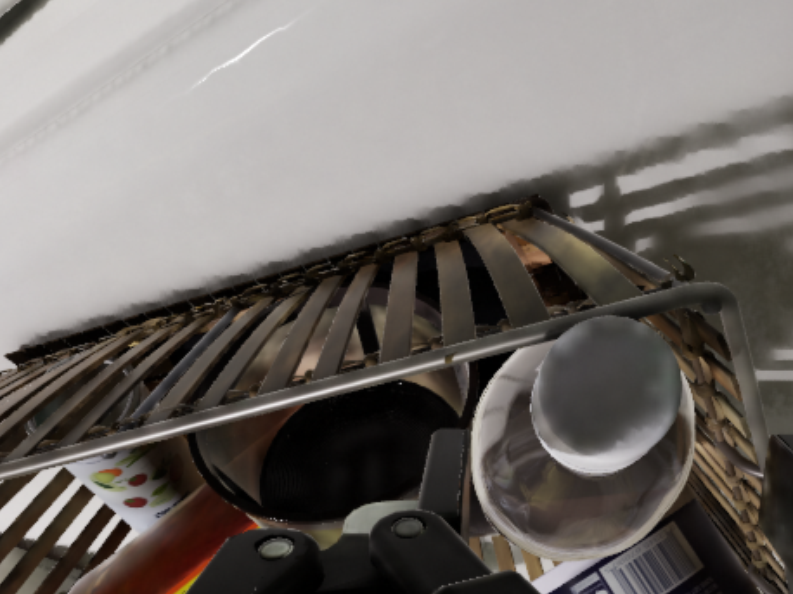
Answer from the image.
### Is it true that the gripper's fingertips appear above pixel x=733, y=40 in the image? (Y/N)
N.

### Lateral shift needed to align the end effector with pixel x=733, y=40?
Right by 0.045 meters.

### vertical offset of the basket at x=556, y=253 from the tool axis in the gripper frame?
Up by 0.032 meters.

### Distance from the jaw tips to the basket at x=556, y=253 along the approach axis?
Roughly 0.059 meters.

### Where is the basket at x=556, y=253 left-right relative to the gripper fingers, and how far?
Left by 0.007 meters.

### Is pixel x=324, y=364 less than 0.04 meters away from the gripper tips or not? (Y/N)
N.

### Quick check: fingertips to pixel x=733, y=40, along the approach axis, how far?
Roughly 0.092 meters.

